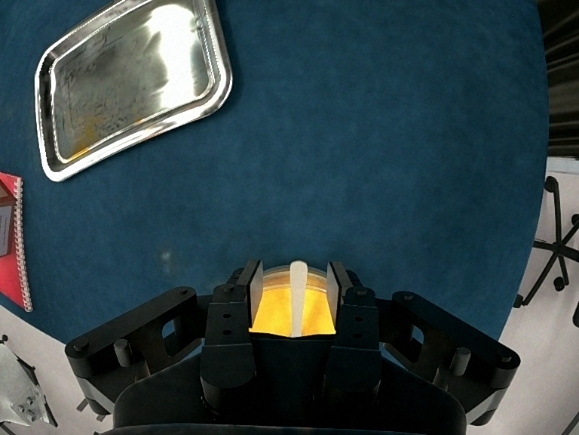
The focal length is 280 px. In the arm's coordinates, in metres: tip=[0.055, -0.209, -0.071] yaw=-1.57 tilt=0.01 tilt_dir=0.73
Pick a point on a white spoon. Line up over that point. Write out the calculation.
White spoon: pixel (301, 273)
Spot straight below the gripper: (295, 267)
Error right in the picture ≈ 0.003 m
Error up in the picture ≈ -0.004 m
Picture right, in the arm's axes = (cos(yaw), sin(yaw)) = (cos(-1.57), sin(-1.57)) = (0.001, -1.000)
Picture up, in the arm's axes = (-sin(yaw), cos(yaw)) = (1.000, 0.001)
Move = error right * picture right + error up * picture up = 0.003 * (0.001, -1.000) + (-0.004) * (1.000, 0.001) = (-0.004, -0.003) m
New position = tip + move = (0.055, -0.209) + (-0.004, -0.003) = (0.051, -0.212) m
Distance to move = sqrt((-0.004)^2 + (-0.003)^2) = 0.005 m
Lined up already (within 0.02 m)? 0.005 < 0.02, so yes
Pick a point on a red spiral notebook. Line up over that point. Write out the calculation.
Red spiral notebook: pixel (19, 289)
Spot straight below the gripper: (295, 267)
Error right in the picture ≈ -0.424 m
Error up in the picture ≈ -0.102 m
Picture right, in the arm's axes = (cos(yaw), sin(yaw)) = (cos(-1.57), sin(-1.57)) = (0.001, -1.000)
Picture up, in the arm's axes = (-sin(yaw), cos(yaw)) = (1.000, 0.001)
Move = error right * picture right + error up * picture up = -0.424 * (0.001, -1.000) + (-0.102) * (1.000, 0.001) = (-0.102, 0.424) m
New position = tip + move = (0.055, -0.209) + (-0.102, 0.424) = (-0.047, 0.215) m
Distance to move = sqrt((-0.102)^2 + 0.424^2) = 0.436 m
Lined up already (within 0.02 m)? 0.436 >= 0.02, so no
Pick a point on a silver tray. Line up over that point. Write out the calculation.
Silver tray: pixel (136, 80)
Spot straight below the gripper: (295, 267)
Error right in the picture ≈ -0.164 m
Error up in the picture ≈ 0.155 m
Picture right, in the arm's axes = (cos(yaw), sin(yaw)) = (cos(-1.57), sin(-1.57)) = (0.001, -1.000)
Picture up, in the arm's axes = (-sin(yaw), cos(yaw)) = (1.000, 0.001)
Move = error right * picture right + error up * picture up = -0.164 * (0.001, -1.000) + 0.155 * (1.000, 0.001) = (0.155, 0.164) m
New position = tip + move = (0.055, -0.209) + (0.155, 0.164) = (0.210, -0.045) m
Distance to move = sqrt(0.155^2 + 0.164^2) = 0.226 m
Lined up already (within 0.02 m)? 0.226 >= 0.02, so no
